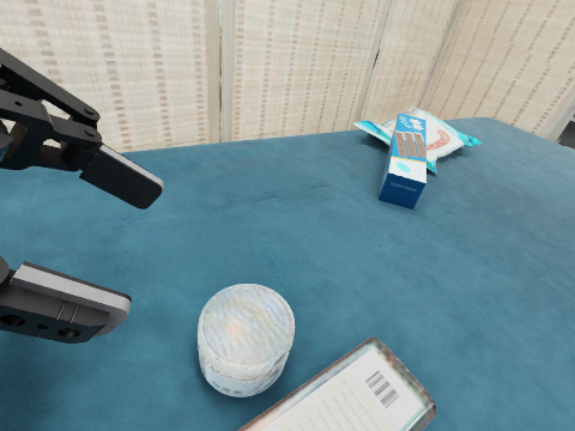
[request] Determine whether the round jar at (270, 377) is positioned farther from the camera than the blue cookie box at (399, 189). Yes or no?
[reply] No
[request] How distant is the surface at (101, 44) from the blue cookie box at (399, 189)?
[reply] Around 43.1 centimeters
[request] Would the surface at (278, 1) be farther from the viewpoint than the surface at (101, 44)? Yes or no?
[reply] Yes
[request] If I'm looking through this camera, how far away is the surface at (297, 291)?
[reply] Around 25.6 centimeters
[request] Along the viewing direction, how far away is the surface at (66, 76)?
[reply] Around 37.5 centimeters
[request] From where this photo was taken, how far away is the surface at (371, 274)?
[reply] Around 28.6 centimeters
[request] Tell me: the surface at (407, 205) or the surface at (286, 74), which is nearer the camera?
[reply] The surface at (407, 205)
